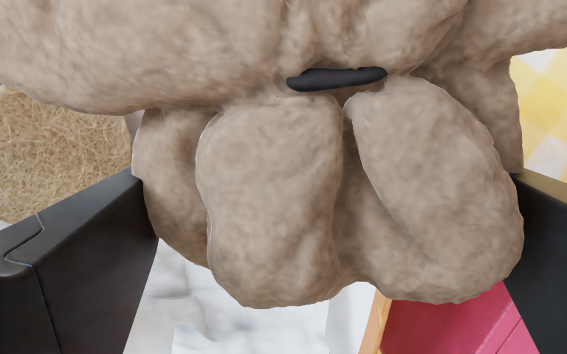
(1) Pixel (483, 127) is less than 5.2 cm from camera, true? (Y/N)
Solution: N
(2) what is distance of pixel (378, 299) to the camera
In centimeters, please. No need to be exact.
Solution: Approximately 21 cm.
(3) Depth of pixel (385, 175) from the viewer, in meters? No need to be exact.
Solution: 0.08 m from the camera.
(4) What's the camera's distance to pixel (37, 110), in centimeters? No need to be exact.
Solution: It's about 21 cm away.
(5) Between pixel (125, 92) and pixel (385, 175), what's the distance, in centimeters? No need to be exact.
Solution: Roughly 5 cm.
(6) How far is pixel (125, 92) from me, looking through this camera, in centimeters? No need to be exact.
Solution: The depth is 8 cm.
